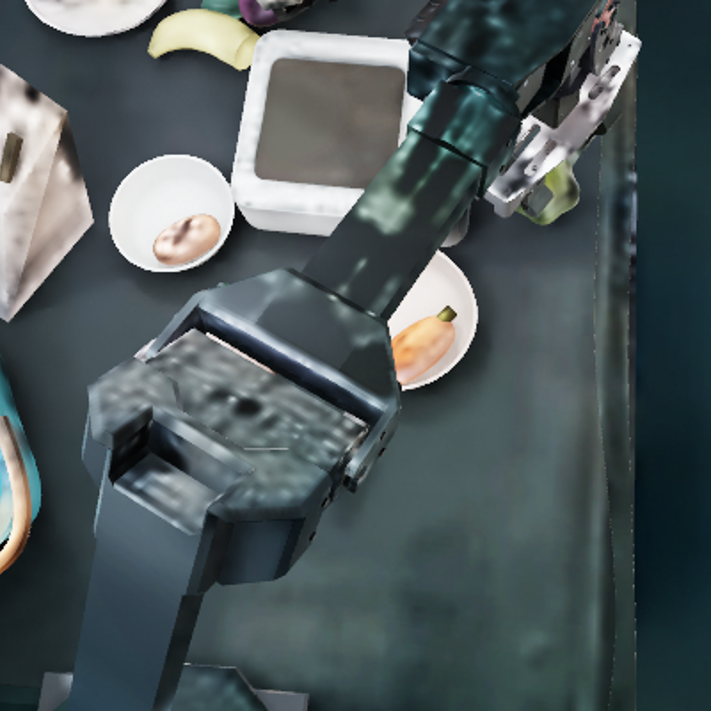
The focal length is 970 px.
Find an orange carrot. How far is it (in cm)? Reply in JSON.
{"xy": [418, 354], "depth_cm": 71.9}
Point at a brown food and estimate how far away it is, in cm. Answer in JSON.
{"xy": [187, 231], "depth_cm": 75.8}
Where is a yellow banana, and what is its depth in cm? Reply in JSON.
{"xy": [219, 43], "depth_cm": 79.9}
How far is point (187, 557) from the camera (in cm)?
35.4
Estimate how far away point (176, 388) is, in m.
0.378
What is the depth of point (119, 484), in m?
0.354
